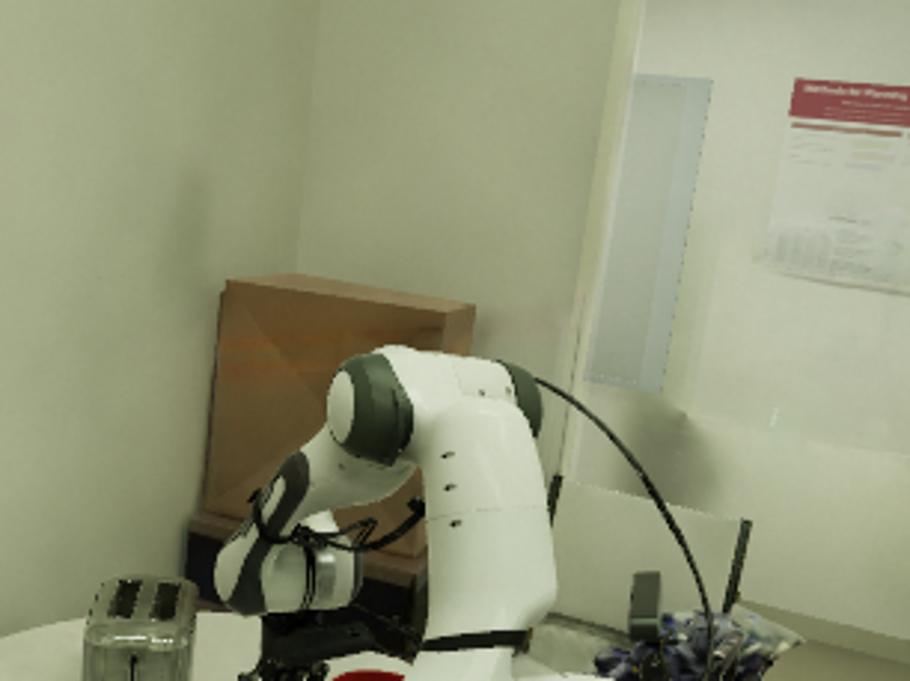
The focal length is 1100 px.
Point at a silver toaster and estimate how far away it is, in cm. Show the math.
Pixel: (144, 634)
Endpoints: (83, 663), (193, 670)
Size in the image = √((193 − 83)² + (670 − 663)²) = 110 px
Physical size ≈ 15.0 cm
Distance = focal length × physical size ÷ size in the image = 1100 × 15.0 ÷ 110 = 150.0 cm
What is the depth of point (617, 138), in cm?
243.5
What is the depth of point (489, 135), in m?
2.52
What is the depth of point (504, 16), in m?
2.47
